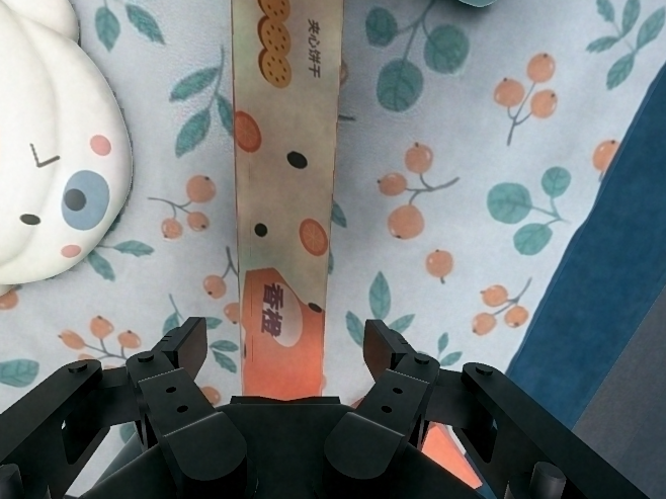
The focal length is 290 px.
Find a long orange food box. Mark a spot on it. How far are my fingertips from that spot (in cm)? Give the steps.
Where the fingertips would meet: at (286, 333), depth ≈ 15.0 cm
Long orange food box: at (275, 54), depth ≈ 13.3 cm
Ahead = object depth - fingertip depth = 13.3 - 15.0 = -1.7 cm
Right of the fingertips ≈ -0.4 cm
Down from the fingertips ≈ -13.0 cm
Total distance = sqrt(ahead^2 + right^2 + down^2) = sqrt((-1.7)^2 + (-0.4)^2 + (-13.0)^2) = 13.1 cm
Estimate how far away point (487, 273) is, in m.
0.250
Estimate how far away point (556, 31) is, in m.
0.207
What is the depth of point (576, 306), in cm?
26.2
